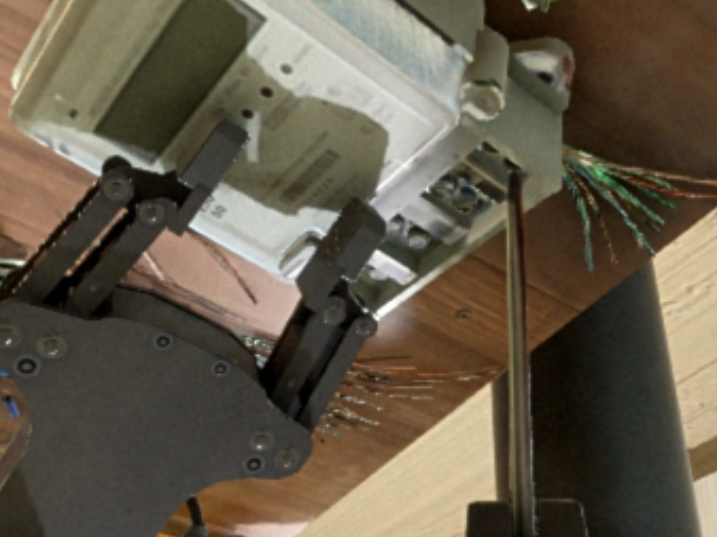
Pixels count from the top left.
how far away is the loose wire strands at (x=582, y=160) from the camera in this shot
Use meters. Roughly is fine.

0.27

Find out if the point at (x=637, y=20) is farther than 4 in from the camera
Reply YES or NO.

YES

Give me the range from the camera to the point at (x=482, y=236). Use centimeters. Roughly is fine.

26

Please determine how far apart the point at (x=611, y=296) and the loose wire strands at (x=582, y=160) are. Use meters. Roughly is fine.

0.31

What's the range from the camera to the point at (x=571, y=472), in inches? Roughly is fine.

19

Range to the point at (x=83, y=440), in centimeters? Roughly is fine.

23

